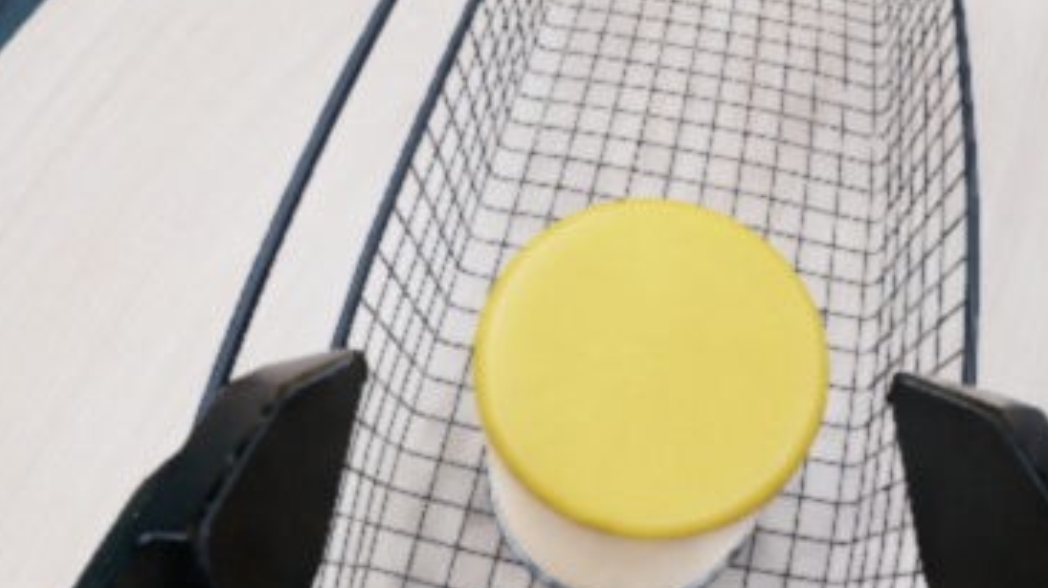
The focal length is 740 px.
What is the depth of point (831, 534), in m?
0.22
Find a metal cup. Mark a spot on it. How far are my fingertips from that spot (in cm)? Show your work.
Where the fingertips would meet: at (640, 375), depth ~ 11.2 cm
Metal cup: at (681, 400), depth ~ 11.5 cm
Forward = object depth - fingertip depth = 11.5 - 11.2 = 0.3 cm
Right of the fingertips ~ 0.7 cm
Down from the fingertips ~ 0.4 cm
Distance = sqrt(forward**2 + right**2 + down**2) = sqrt(0.3**2 + 0.7**2 + 0.4**2) = 0.9 cm
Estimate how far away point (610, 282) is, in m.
0.12
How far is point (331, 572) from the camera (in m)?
0.22
